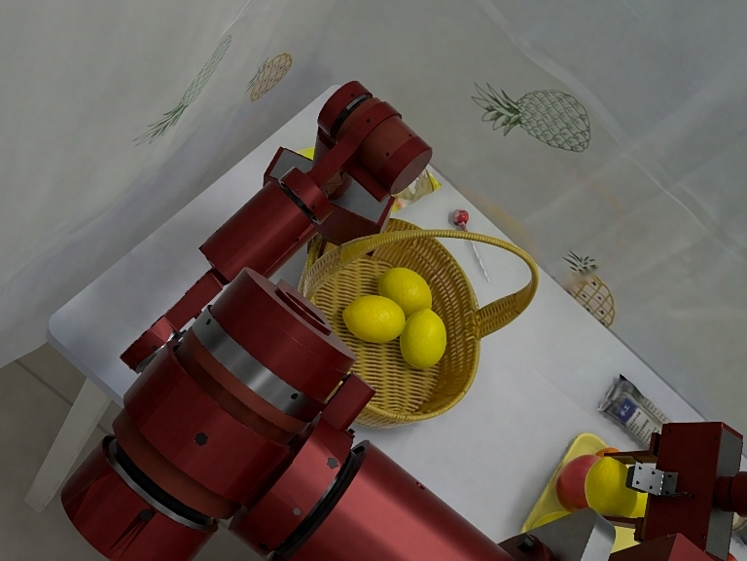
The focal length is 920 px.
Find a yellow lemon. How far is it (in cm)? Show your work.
Pixel: (388, 317)
Edges: (343, 318), (405, 318)
Size in pixels = 405 − 343 = 62 px
True size ≈ 7.8 cm
Depth = focal length × true size ÷ size in pixels = 920 × 7.8 ÷ 62 = 115.7 cm
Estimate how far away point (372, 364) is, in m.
1.165
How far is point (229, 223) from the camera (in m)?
0.849
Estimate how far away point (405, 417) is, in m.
1.073
